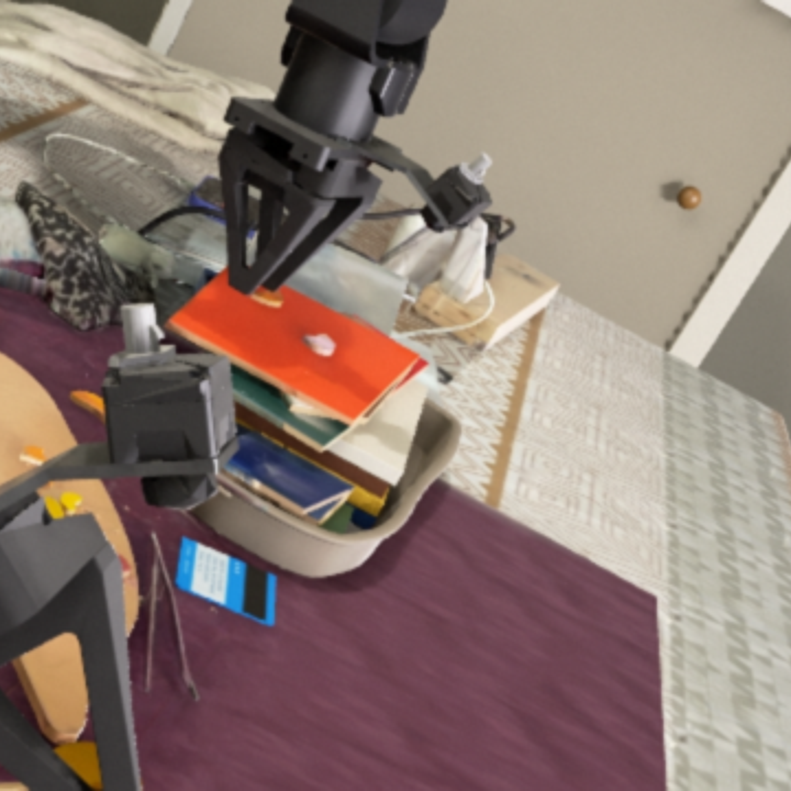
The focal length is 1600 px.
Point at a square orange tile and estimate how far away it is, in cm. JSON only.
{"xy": [251, 328], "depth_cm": 94.3}
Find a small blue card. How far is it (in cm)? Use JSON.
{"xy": [212, 565], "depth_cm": 82.0}
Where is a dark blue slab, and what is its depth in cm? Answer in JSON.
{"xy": [286, 475], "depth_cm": 86.3}
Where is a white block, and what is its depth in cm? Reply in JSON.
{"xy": [370, 438], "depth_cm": 92.5}
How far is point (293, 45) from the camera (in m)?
0.86
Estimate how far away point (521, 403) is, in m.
1.28
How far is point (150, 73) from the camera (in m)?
1.47
